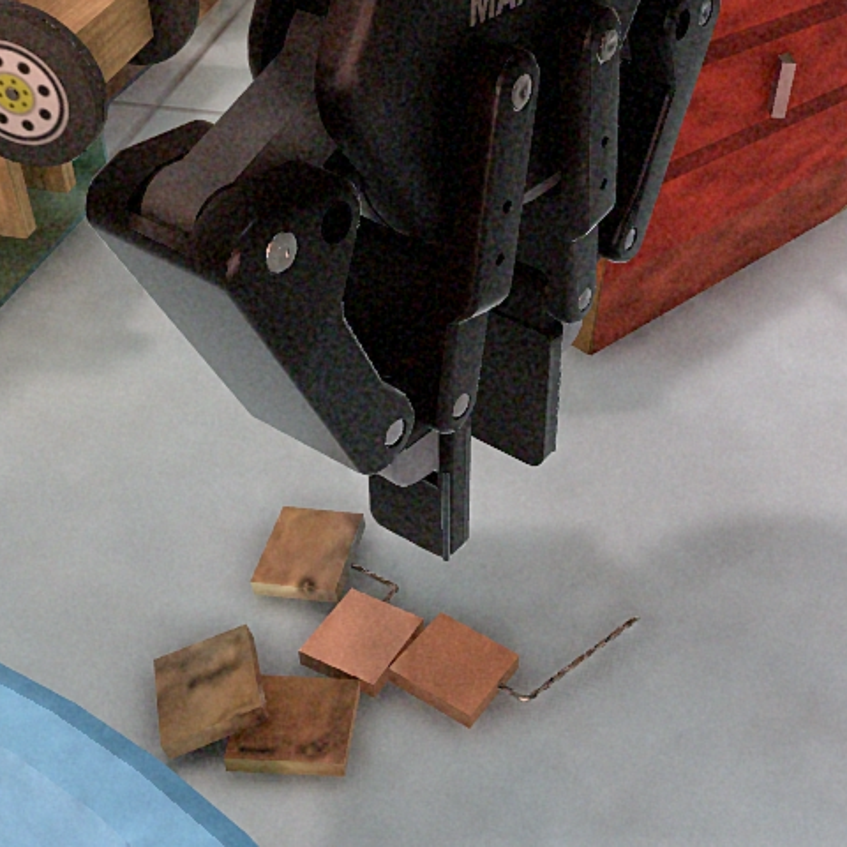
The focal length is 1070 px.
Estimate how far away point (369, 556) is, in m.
0.310
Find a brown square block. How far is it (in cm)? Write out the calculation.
Location: (322, 729)
Edges: (289, 774), (294, 676)
Span in pixels = sqrt((294 - 289)^2 + (774 - 676)^2) = 98 px
Actual span: about 2.5 cm
Distance = focal length * actual span / span in pixels = 1070 * 2.5 / 98 = 27.3 cm
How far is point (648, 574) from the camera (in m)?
0.315
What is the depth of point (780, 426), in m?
0.374
